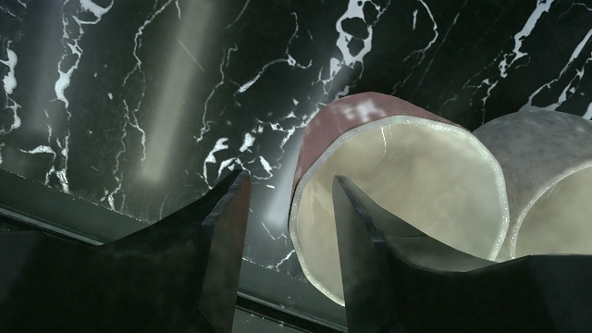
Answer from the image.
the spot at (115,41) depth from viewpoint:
22cm
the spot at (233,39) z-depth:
22cm
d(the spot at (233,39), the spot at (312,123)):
8cm
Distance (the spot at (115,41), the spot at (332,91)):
14cm
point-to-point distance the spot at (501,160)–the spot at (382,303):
14cm
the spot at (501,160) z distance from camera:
18cm
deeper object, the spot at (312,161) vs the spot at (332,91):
the spot at (332,91)
